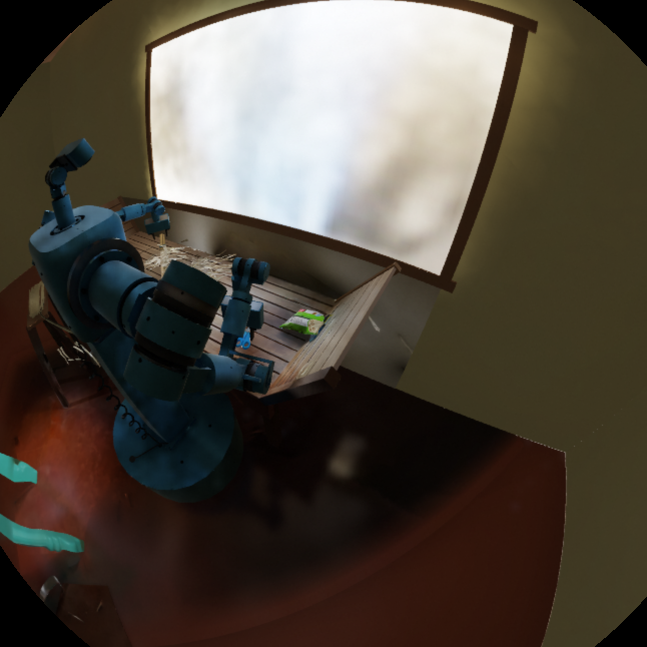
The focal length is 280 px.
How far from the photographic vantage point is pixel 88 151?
0.318m

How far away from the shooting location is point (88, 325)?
1.287 feet

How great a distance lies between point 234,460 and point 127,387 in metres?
0.564

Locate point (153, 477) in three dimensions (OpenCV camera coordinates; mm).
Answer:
(-634, 552, 780)

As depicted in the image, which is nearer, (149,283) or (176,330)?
(176,330)

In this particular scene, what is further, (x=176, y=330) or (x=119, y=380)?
(x=119, y=380)

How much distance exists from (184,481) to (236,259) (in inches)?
30.66

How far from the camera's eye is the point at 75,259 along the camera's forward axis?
0.338 m

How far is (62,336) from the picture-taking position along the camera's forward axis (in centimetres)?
110.1

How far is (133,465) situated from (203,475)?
302mm

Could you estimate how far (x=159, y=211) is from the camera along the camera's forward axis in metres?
1.142

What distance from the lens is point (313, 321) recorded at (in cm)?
101.6

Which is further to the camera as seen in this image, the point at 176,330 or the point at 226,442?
the point at 226,442

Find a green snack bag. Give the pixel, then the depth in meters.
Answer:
(301, 325), 1.031 meters

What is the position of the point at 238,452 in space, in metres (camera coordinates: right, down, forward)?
(-0.364, 0.538, 1.052)

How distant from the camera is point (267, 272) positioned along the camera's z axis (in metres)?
0.793

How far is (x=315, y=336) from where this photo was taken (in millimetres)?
992

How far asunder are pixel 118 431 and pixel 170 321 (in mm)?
982
